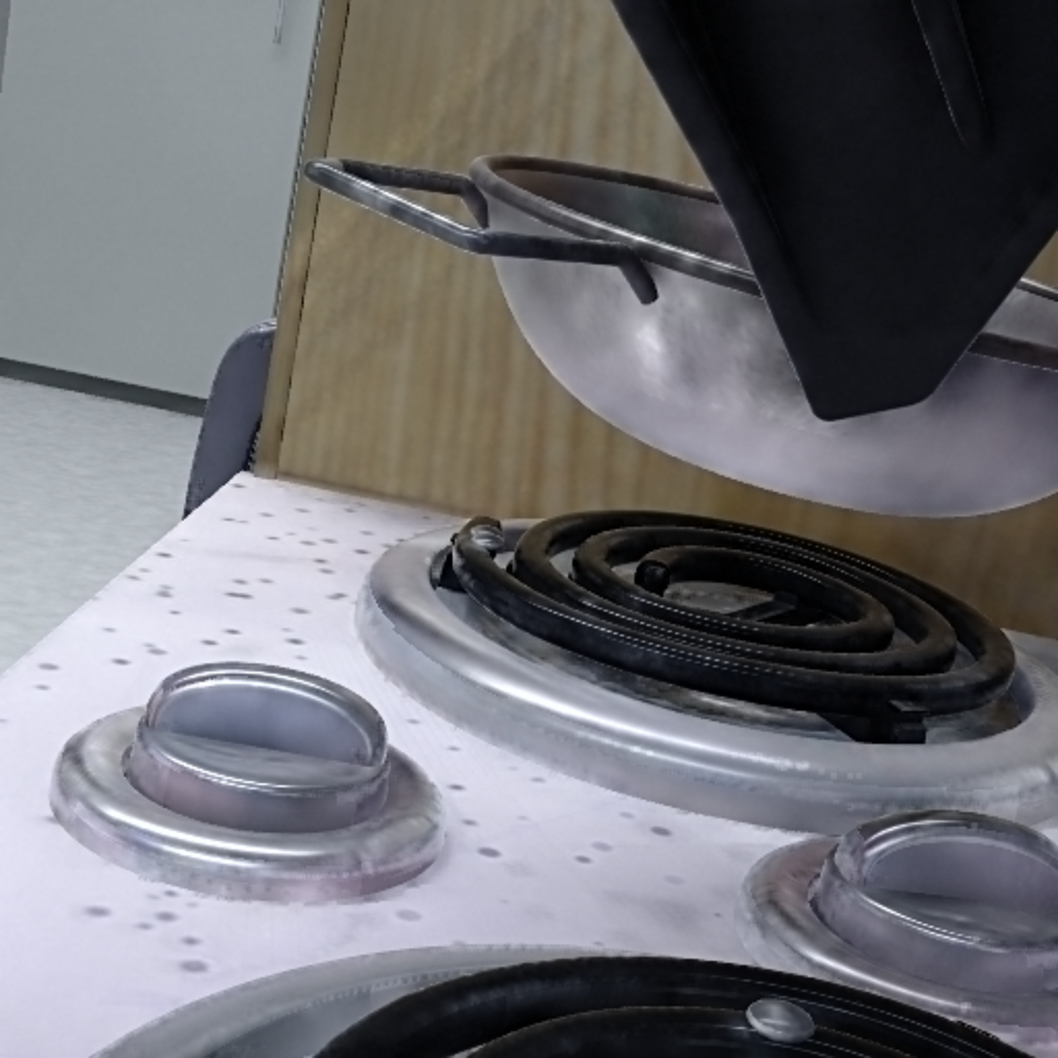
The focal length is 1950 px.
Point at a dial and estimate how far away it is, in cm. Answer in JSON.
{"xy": [263, 771], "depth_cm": 25.2}
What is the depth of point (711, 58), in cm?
17.3
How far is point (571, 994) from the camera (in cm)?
19.8
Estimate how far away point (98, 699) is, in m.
0.296
